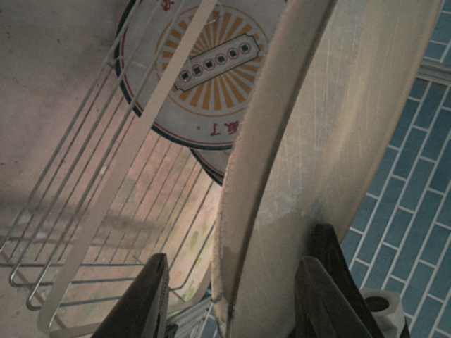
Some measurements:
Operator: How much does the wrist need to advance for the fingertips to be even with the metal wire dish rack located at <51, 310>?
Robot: About 2.7 in
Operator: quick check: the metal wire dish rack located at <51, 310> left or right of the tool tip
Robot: Left
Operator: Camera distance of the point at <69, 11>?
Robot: About 11.7 in
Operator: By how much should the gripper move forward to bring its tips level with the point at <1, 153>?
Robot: About 6.6 in
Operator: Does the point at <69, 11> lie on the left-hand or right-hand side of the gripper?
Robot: Left
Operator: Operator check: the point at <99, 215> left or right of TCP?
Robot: Left
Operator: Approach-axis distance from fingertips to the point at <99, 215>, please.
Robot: About 4.5 in
